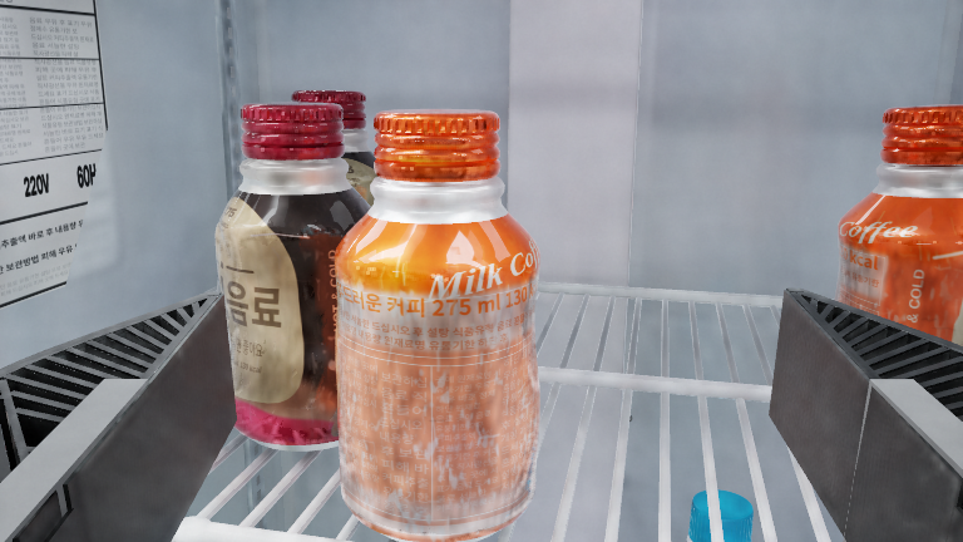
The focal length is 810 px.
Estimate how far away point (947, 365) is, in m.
0.117
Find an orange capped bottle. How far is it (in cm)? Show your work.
Pixel: (463, 430)
Endpoints: (336, 359), (536, 359)
Size in pixels = 536 − 336 = 200 px
Actual size ≈ 6.1 cm
Distance = focal length × actual size / size in pixels = 810 × 6.1 / 200 = 24.7 cm
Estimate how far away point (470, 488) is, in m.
0.243
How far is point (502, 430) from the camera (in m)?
0.244
